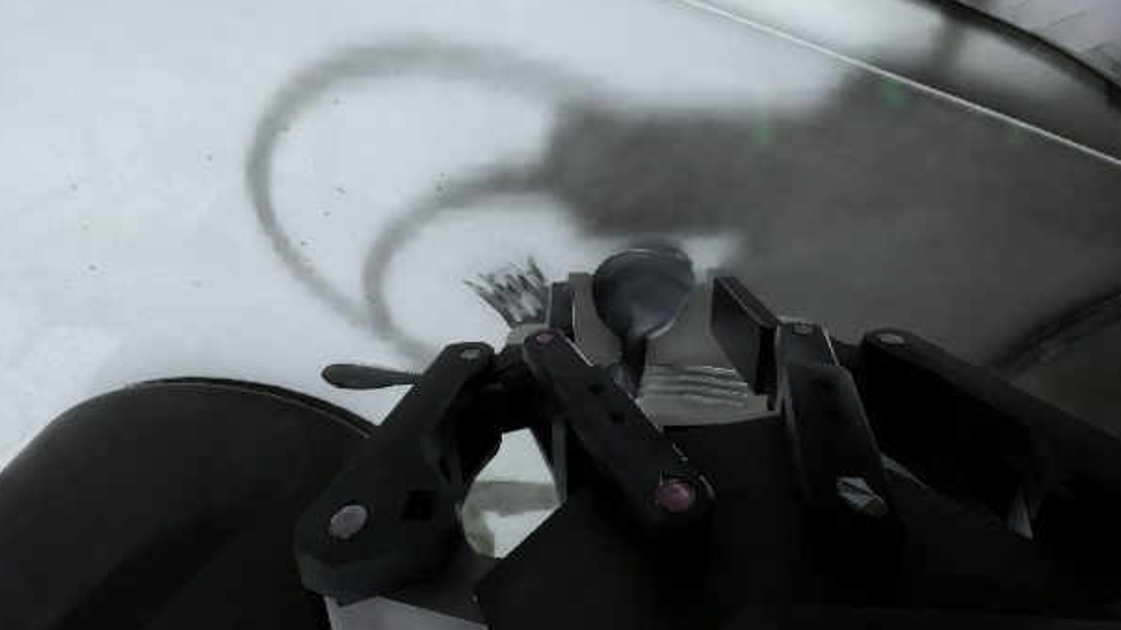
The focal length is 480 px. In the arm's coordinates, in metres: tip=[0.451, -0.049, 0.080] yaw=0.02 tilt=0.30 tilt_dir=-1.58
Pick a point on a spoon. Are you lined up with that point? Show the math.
Spoon: at (627, 279)
Spot straight below the gripper: (634, 270)
Offset right in the picture ≈ -0.002 m
Offset up in the picture ≈ -0.004 m
Picture right, in the arm's axes = (cos(yaw), sin(yaw)) = (cos(0.02), sin(0.02)) = (1.000, 0.020)
Picture up, in the arm's axes = (-sin(yaw), cos(yaw)) = (-0.020, 1.000)
Move = offset right × picture right + offset up × picture up = -0.002 × (1.000, 0.020) + (-0.004) × (-0.020, 1.000) = (-0.002, -0.004) m
Goal = tip + move = (0.451, -0.049) + (-0.002, -0.004) = (0.449, -0.053) m
Distance to move = √((-0.002)² + (-0.004)²) = 0.004 m
Lined up (within 0.02 m)? 0.004 < 0.02, so yes
